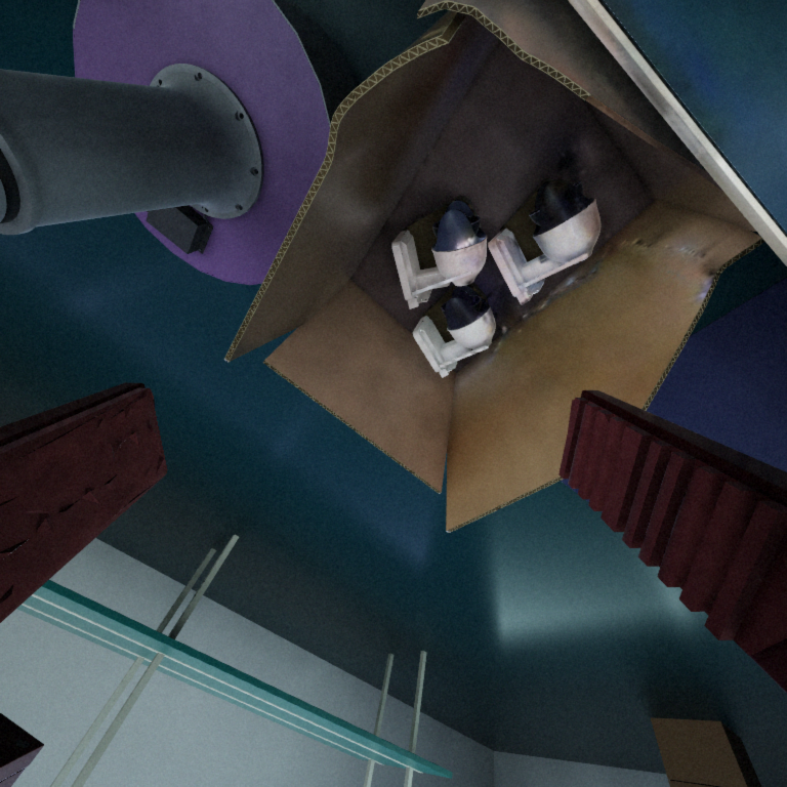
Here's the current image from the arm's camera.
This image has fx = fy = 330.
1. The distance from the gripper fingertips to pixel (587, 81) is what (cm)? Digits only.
35.7
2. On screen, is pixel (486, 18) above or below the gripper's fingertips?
above
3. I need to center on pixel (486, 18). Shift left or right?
right
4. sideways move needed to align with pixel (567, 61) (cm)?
right 15.4
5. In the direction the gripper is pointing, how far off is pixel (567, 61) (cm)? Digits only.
25.0
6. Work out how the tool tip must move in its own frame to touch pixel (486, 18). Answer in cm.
right 8.6, up 22.2 and forward 24.6
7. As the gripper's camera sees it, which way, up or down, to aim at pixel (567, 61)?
up
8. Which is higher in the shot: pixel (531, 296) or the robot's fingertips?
pixel (531, 296)
